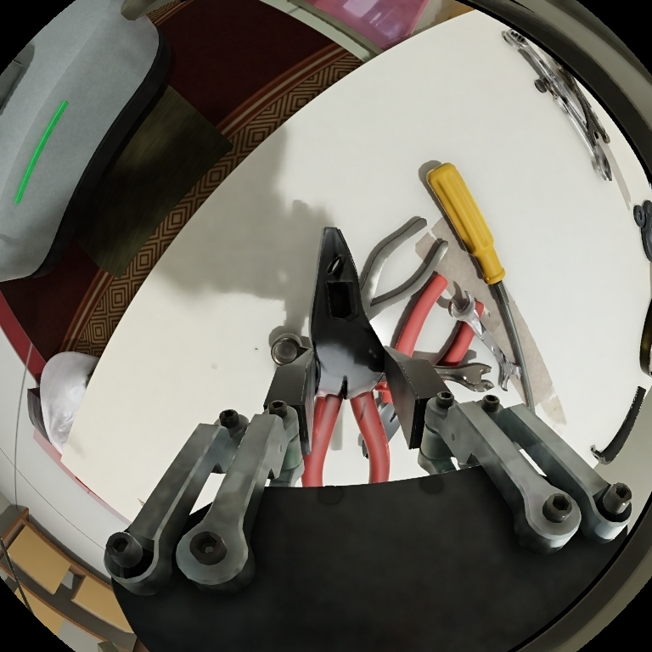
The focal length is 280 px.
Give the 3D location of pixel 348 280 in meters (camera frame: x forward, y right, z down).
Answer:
(0.120, 0.010, -0.019)

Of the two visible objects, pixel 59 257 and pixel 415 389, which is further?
pixel 59 257

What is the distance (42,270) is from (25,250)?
0.313 feet

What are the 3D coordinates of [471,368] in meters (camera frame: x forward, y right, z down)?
(0.193, 0.110, 0.032)

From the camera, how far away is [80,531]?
731 millimetres

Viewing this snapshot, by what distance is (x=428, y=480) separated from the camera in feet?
0.15

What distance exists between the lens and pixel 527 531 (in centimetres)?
2.7

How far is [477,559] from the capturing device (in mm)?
28

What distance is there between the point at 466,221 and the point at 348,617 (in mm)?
202

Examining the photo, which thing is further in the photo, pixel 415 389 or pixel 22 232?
pixel 22 232

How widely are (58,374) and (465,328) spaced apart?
0.69 metres

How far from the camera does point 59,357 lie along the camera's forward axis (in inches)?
16.15

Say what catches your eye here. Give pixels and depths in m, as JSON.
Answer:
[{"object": "red handled side cutters", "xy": [418, 314], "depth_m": 0.190}, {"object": "slip joint pliers", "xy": [371, 278], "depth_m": 0.184}, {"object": "yellow screwdriver", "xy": [480, 246], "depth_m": 0.171}, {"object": "red handled combination pliers", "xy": [356, 356], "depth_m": 0.125}]

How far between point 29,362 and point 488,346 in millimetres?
1086

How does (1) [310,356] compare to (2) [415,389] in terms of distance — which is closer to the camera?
(2) [415,389]

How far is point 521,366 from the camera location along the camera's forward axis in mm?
208

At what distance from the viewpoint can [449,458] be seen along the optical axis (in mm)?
72

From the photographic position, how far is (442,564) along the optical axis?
29 millimetres
